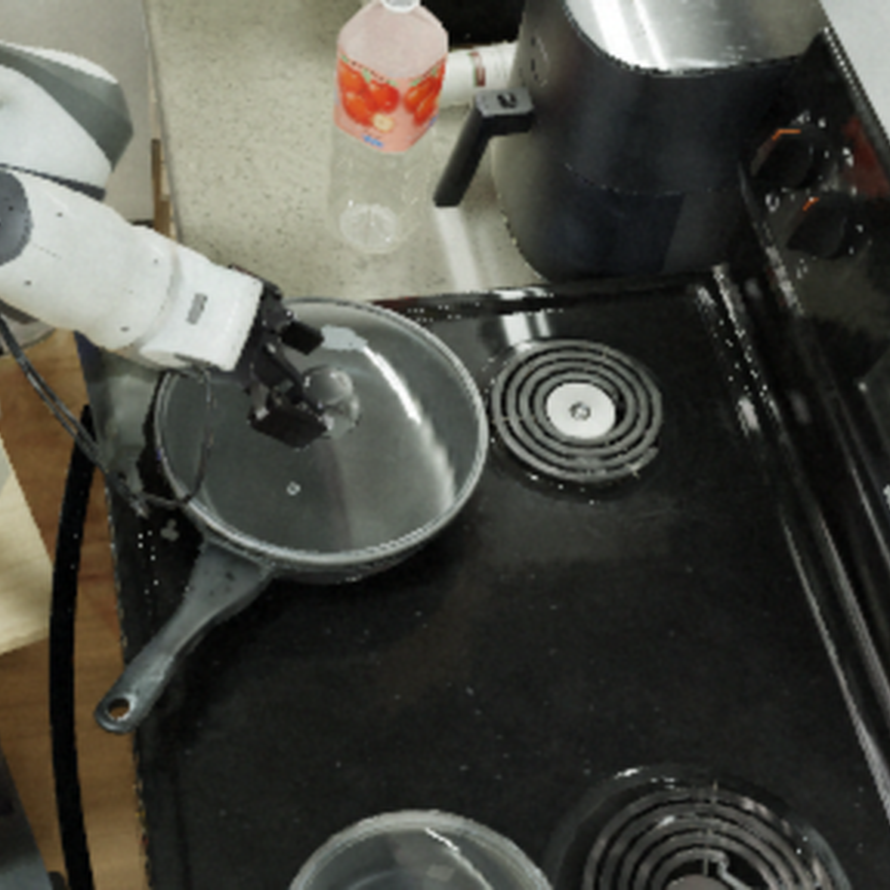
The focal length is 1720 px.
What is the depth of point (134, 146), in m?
2.56
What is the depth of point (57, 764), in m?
1.35
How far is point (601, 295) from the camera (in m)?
1.55
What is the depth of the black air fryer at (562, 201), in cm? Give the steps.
True span ≈ 22.4 cm
Edge pixels: (463, 120), (652, 274)
Span in pixels = √((652 − 463)² + (274 − 120)²) = 244 px
Depth = focal length × true span / span in pixels = 1720 × 22.4 / 244 = 157.9 cm
